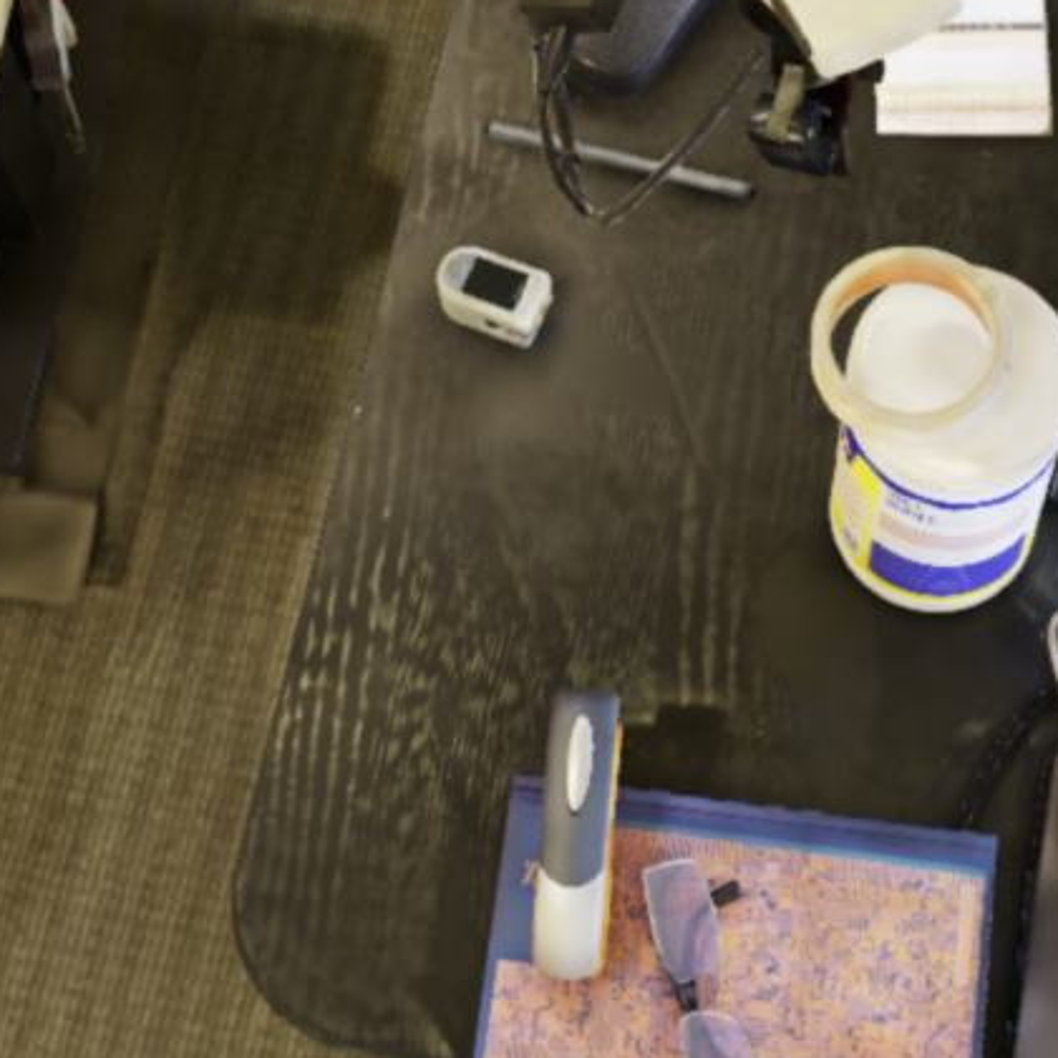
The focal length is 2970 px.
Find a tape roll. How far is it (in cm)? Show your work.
Position in the image: (862, 280)
Edge pixels: (811, 347), (1012, 347)
Apparent span = 1012 - 811 = 201 px
Actual span ≈ 9.3 cm
Depth = focal length × actual span / apparent span = 2970 × 9.3 / 201 = 137.4 cm
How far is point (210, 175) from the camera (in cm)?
252.6
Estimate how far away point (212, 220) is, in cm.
250.5
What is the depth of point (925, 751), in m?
1.533
